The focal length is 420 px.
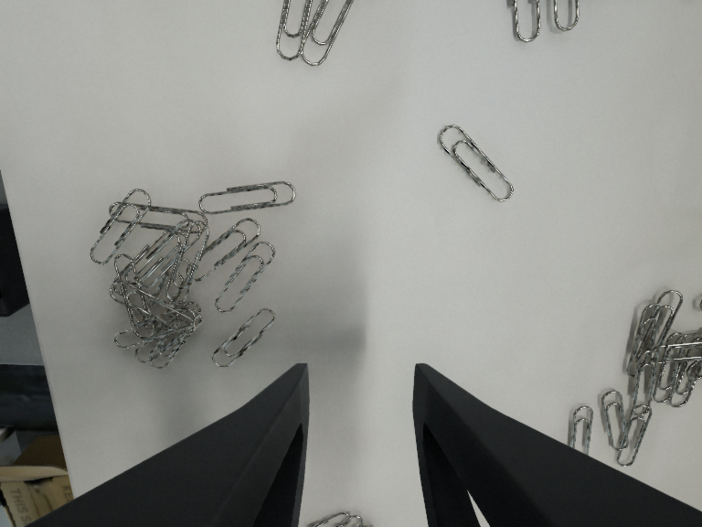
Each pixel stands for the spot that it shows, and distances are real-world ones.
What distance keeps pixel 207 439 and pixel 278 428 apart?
0.043 ft

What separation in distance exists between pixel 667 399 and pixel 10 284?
0.798 metres

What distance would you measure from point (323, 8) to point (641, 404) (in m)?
0.163

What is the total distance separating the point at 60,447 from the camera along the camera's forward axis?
3.341 feet

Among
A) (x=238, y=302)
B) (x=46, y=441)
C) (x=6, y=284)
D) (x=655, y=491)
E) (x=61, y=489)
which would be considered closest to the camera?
(x=655, y=491)

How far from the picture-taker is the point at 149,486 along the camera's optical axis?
0.046 m

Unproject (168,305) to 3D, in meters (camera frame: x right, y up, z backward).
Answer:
(-0.057, -0.013, -0.132)

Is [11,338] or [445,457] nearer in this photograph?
[445,457]

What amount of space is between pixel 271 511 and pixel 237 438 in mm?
34

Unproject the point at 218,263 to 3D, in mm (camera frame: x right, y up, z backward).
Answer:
(-40, 0, -129)

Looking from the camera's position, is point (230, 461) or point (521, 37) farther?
point (521, 37)

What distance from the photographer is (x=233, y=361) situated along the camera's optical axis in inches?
5.56

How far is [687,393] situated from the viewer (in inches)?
5.88

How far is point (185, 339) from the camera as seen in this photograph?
0.451ft

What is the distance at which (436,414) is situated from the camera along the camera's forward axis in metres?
0.080

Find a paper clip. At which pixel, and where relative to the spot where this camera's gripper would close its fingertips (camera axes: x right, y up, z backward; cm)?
(477, 153), offset (3.3, 6.1, -1.2)

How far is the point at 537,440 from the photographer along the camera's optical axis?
0.057 metres

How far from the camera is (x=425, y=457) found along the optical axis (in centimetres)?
9.0
